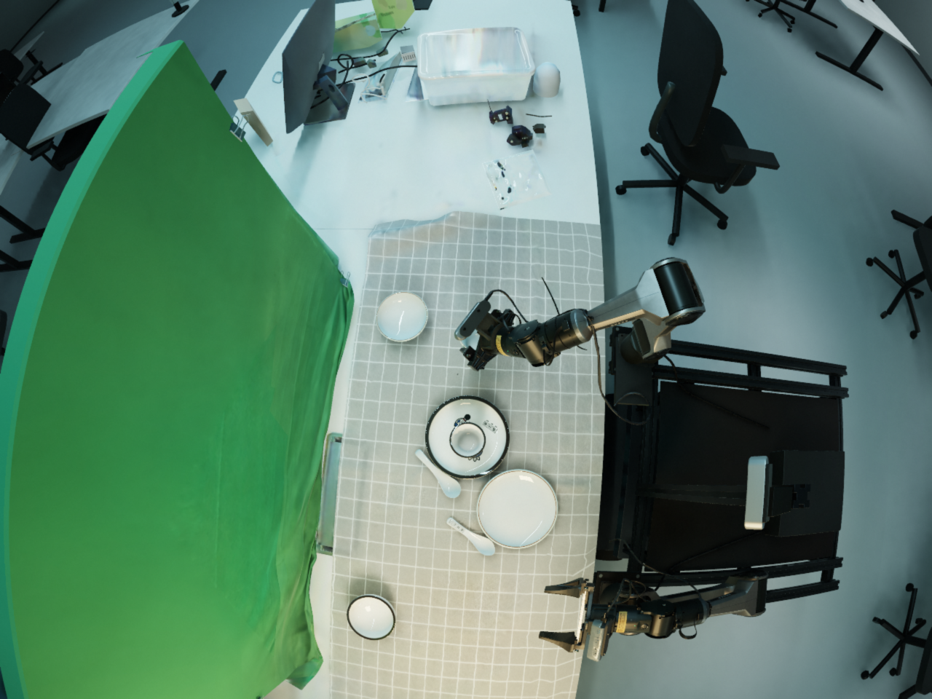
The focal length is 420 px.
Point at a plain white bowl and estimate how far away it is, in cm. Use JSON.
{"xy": [399, 308], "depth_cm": 103.9}
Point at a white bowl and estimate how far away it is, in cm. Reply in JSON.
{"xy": [378, 620], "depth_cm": 82.9}
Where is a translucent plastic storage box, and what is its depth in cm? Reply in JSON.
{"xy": [444, 95], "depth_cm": 120.4}
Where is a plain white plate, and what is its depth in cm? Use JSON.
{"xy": [522, 523], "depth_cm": 88.9}
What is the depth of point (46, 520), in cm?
23.2
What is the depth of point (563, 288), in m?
1.049
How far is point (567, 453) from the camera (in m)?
0.935
